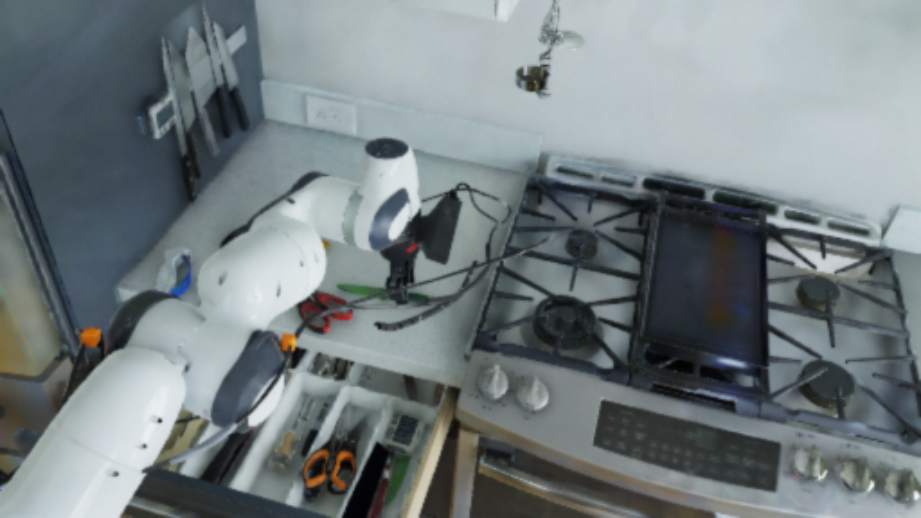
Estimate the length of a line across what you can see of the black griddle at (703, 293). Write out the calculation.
Physical size: about 22.2 cm
Edge pixels: (646, 284), (767, 303)
Size in pixels = sqrt((767 - 646)^2 + (303 - 284)^2) = 122 px
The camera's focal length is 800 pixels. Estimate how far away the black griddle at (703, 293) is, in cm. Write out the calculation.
Distance = focal length * physical size / size in pixels = 800 * 22.2 / 122 = 145.6 cm
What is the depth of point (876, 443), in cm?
132.7
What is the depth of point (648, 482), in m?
1.278
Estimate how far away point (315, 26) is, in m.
1.780
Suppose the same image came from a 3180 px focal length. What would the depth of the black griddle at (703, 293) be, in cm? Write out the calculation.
Distance = focal length * physical size / size in pixels = 3180 * 22.2 / 122 = 578.7 cm
